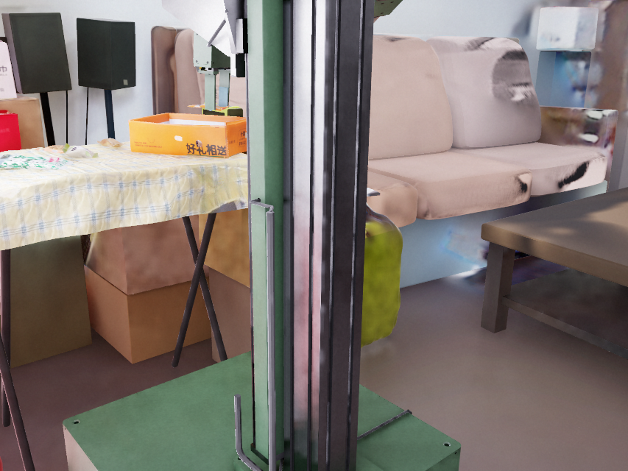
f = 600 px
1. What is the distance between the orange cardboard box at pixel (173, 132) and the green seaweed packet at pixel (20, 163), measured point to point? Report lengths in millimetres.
327
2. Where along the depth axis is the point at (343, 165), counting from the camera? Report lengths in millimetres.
759
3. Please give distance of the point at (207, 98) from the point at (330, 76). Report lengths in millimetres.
686
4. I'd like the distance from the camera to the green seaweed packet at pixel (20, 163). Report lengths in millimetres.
1178
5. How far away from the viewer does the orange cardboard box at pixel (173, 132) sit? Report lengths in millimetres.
1353
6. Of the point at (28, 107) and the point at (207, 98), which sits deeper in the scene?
point at (28, 107)
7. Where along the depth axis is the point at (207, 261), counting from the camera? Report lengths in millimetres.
1712
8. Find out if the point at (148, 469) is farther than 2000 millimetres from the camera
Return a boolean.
False
